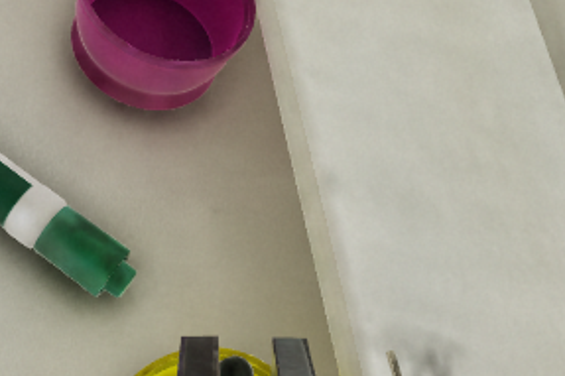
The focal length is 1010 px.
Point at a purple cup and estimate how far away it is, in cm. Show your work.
Location: (146, 24)
Endpoints: (74, 6), (253, 24)
Apparent span = sqrt((253 - 74)^2 + (24 - 6)^2) = 180 px
True span: about 5.8 cm
Distance from the camera = focal length * true span / apparent span = 1010 * 5.8 / 180 = 32.5 cm
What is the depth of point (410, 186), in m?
0.27
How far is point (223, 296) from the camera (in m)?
0.32
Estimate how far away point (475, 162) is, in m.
0.28
